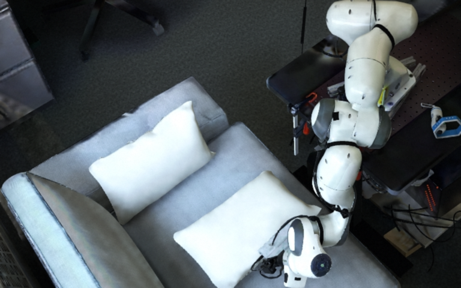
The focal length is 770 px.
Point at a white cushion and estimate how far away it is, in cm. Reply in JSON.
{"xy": [150, 167], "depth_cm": 265.4}
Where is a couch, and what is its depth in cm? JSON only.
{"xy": [72, 243], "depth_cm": 225.9}
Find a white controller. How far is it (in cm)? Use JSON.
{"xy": [436, 113], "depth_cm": 240.3}
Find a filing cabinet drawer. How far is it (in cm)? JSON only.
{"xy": [25, 98], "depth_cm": 353.1}
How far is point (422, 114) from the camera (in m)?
2.45
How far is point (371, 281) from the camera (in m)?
2.49
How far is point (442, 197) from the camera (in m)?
2.79
